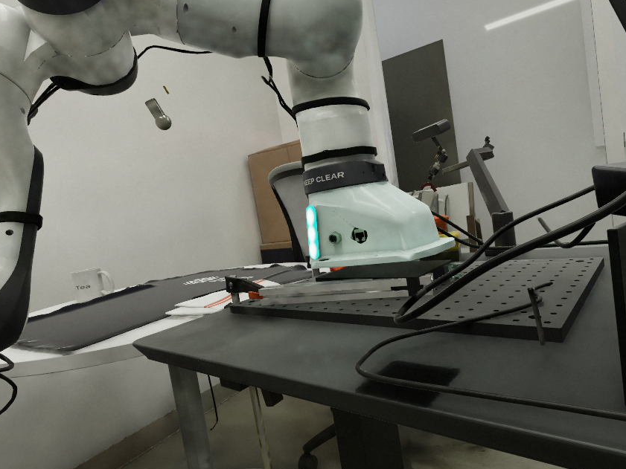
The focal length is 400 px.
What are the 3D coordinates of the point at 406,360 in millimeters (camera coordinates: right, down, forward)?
(79, 107, 331)

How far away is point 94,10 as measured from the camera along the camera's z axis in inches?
19.61

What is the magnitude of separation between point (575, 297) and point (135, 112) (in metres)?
1.934

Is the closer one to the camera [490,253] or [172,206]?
[490,253]

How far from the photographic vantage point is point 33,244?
0.495 metres

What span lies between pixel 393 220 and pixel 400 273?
74mm

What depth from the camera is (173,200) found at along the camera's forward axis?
1980mm

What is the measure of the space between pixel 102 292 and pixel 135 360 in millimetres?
592

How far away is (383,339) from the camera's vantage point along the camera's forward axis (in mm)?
392

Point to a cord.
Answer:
(445, 389)

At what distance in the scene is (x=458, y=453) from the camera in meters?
1.358

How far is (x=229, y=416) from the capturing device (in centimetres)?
192.6

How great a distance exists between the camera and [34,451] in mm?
1440

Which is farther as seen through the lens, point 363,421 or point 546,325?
point 363,421

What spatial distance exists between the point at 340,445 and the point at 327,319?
30.2 centimetres

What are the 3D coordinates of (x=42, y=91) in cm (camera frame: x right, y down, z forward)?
(-102.4, -54.6, 157.0)

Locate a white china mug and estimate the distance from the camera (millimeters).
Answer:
[85,285], 1266 millimeters

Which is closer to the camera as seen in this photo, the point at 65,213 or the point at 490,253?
the point at 490,253

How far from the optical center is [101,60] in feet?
1.816
